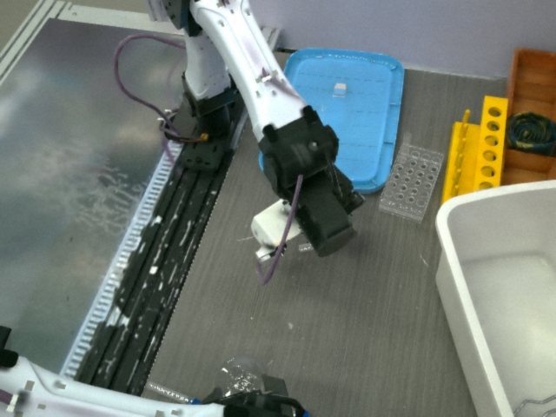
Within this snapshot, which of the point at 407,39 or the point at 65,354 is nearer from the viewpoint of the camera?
the point at 65,354

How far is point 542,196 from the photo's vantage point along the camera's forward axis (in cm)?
76.6

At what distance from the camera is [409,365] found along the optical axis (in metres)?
0.821

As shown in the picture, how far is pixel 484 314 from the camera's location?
849 mm

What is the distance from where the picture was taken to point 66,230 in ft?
3.264

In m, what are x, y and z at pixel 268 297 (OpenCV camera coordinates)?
(-0.016, 0.143, 0.897)

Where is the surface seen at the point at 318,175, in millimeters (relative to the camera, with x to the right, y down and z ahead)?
(49, -40, 681)

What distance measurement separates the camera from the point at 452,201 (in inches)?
29.72

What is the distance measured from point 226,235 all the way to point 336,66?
0.435 m

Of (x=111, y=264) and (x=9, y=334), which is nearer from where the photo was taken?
(x=9, y=334)

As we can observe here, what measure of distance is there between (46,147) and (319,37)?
0.621 metres

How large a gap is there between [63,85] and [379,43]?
68.2 centimetres

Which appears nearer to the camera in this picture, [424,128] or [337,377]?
[337,377]

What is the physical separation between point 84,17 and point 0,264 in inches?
25.31

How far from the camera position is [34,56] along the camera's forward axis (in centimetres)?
125.2

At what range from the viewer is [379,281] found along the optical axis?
35.29 inches

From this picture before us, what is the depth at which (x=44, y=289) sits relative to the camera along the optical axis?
93.5 centimetres
